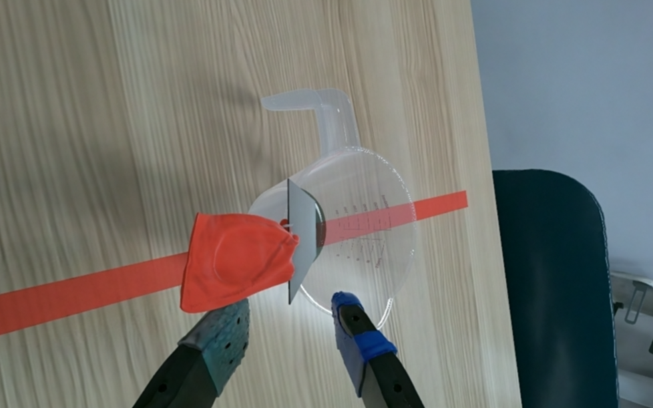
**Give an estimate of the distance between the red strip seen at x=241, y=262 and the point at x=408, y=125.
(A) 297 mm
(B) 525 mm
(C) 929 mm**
(A)

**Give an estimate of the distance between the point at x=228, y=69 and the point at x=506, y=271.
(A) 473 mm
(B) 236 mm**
(A)

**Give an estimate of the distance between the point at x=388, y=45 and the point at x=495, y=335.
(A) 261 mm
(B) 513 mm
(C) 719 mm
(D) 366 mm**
(D)

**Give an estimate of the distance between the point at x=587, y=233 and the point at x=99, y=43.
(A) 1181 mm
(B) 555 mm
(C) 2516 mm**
(B)

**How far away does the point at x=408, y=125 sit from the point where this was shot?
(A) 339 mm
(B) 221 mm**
(A)

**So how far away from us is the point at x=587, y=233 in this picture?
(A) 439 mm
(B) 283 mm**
(A)

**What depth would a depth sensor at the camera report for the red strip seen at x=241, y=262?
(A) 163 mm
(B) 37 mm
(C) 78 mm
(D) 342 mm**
(C)

